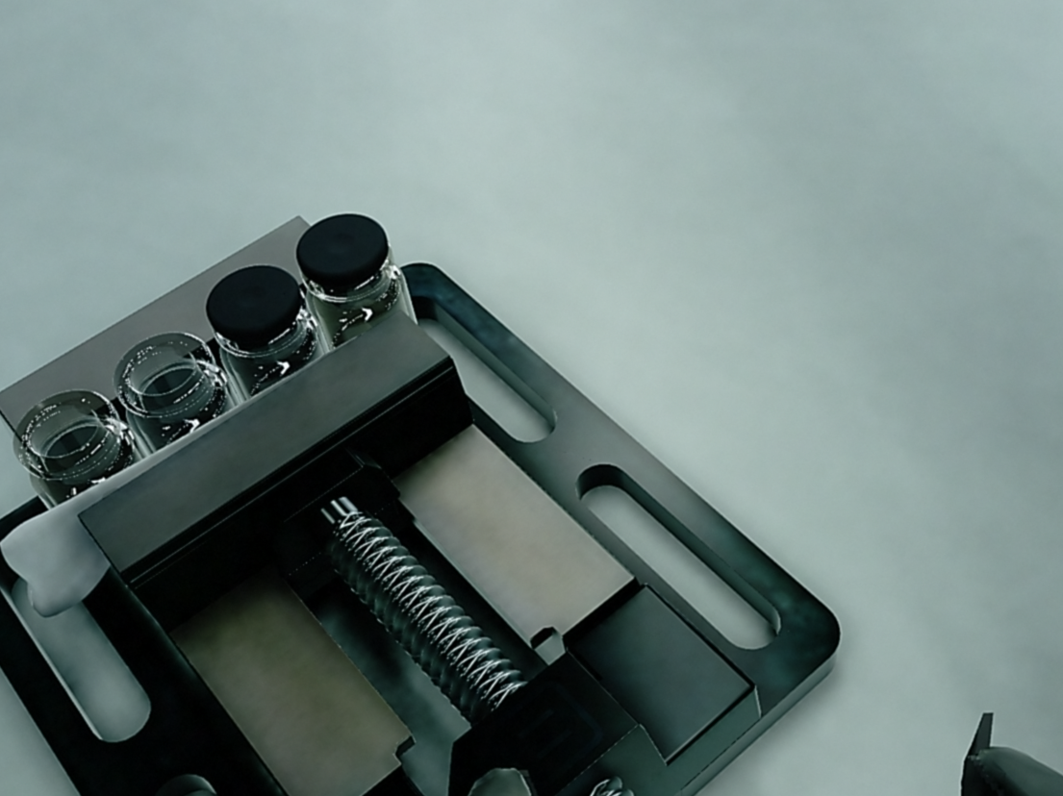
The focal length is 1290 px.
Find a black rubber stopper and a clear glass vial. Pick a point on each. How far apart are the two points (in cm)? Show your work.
Black rubber stopper: at (347, 250), depth ≈ 26.6 cm
Clear glass vial: at (179, 381), depth ≈ 27.2 cm
Gap in the image plane ≈ 4.6 cm
Depth gap = 27.2 - 26.6 = 0.6 cm
Total distance = √(gap in the image plane² + depth gap²) = √(4.6² + 0.6²) = 4.6 cm
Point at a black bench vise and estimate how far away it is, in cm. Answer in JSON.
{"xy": [332, 460], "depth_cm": 25.7}
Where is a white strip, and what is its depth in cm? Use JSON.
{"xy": [70, 569], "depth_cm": 25.1}
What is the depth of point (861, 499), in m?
0.291
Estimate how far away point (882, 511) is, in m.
0.288
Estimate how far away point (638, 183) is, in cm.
36.0
